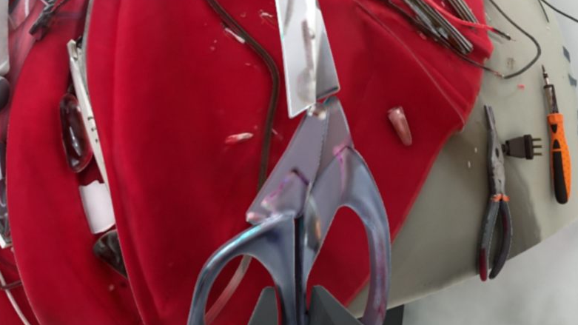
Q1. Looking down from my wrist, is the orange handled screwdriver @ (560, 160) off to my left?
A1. nope

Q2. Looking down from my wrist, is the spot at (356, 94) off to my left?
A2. nope

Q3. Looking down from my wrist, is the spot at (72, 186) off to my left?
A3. yep

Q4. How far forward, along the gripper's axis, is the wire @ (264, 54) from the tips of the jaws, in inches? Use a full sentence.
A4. Ignoring sideways offset, the wire @ (264, 54) is ahead of the fingertips along the gripper's axis by 5 inches.

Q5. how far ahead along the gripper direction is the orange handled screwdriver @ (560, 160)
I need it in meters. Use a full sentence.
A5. The orange handled screwdriver @ (560, 160) lies ahead of the gripper tips, along the gripper axis, by 0.13 meters.

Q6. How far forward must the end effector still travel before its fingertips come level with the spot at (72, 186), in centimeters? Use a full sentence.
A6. The gripper's remaining advance to be level with the spot at (72, 186) is 8 centimeters.

